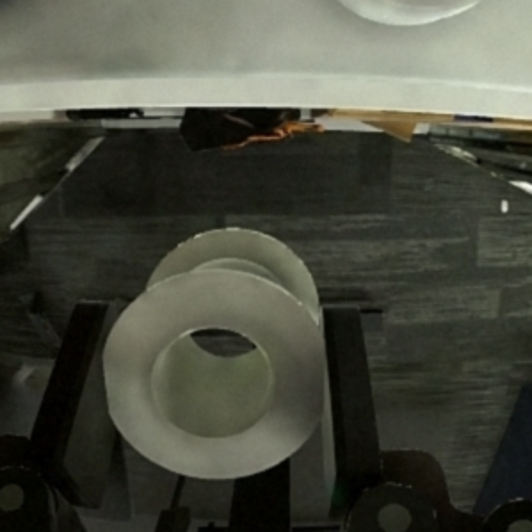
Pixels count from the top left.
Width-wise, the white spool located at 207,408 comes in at 4.0 cm.
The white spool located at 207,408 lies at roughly 10.4 cm from the camera.
